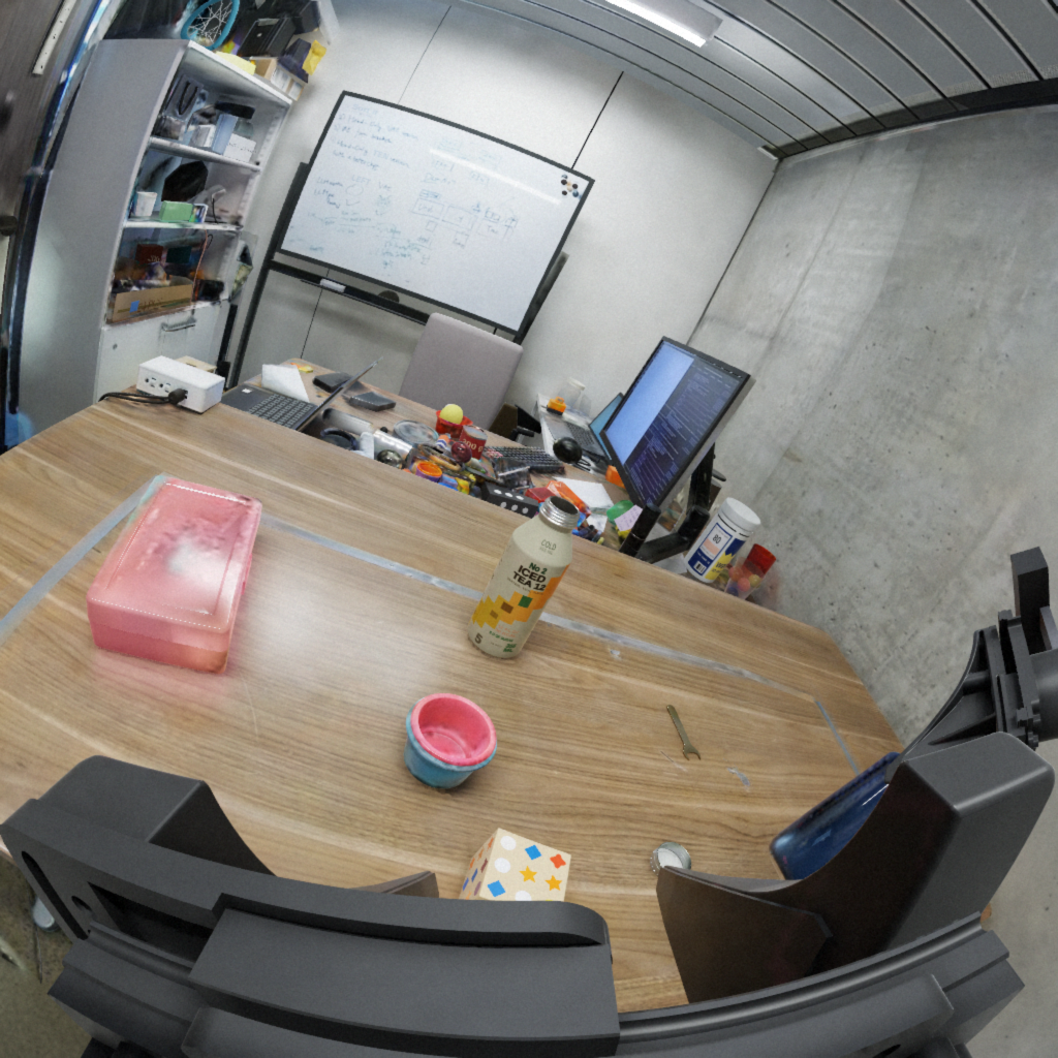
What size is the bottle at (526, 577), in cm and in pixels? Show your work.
Physical size ≈ 18.3 cm
Opposite edges: (488, 653), (566, 499)
Size in pixels = √((566 − 488)² + (653 − 499)²) = 173 px
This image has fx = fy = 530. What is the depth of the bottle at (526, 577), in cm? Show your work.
Depth = focal length × physical size ÷ size in pixels = 530 × 18.3 ÷ 173 = 56.1 cm
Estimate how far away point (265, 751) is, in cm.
34.4
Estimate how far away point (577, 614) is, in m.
0.703
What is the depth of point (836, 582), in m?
1.109
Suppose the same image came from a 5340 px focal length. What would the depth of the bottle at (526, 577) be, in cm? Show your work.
Depth = focal length × physical size ÷ size in pixels = 5340 × 18.3 ÷ 173 = 564.9 cm
